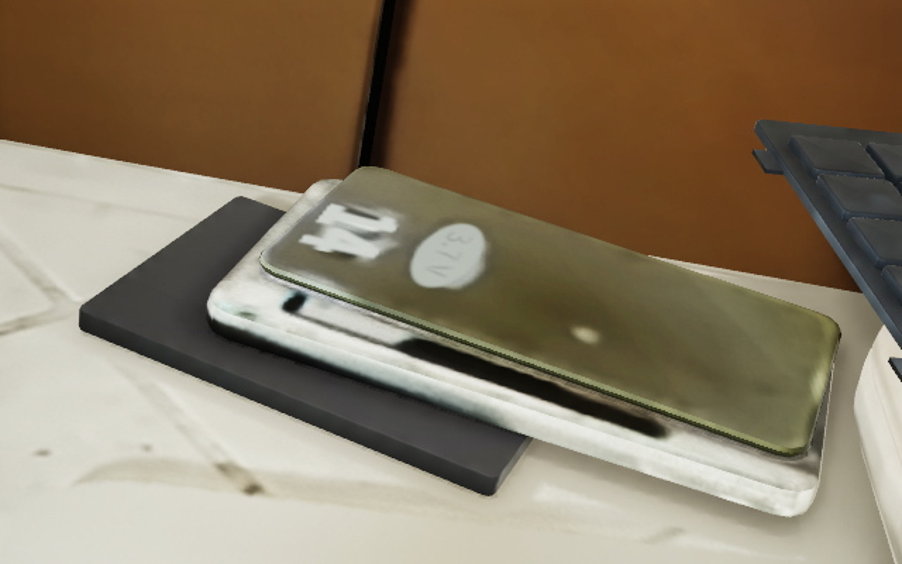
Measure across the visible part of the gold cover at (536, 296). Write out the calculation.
True size ≈ 11.7 cm
Endpoints: (300, 217), (825, 393)
Apparent size = √((825 - 300)² + (393 - 217)²) = 554 px
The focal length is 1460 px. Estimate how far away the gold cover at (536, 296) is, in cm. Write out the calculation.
Depth = focal length · true size / apparent size = 1460 · 11.7 / 554 = 30.8 cm
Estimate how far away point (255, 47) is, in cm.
44.1
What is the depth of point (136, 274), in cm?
30.8
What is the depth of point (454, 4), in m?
0.431
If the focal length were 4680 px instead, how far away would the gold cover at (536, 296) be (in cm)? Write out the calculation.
Depth = focal length · true size / apparent size = 4680 · 11.7 / 554 = 98.8 cm
